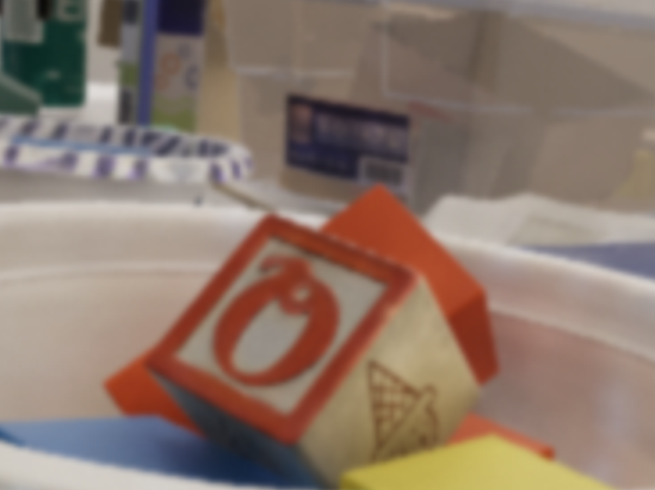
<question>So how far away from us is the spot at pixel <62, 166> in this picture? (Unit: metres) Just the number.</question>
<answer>0.458</answer>
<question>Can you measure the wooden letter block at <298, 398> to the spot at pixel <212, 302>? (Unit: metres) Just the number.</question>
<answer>0.023</answer>
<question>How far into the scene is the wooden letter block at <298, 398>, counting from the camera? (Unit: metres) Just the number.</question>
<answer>0.156</answer>
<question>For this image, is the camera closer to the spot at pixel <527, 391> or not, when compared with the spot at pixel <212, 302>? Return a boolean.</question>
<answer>false</answer>
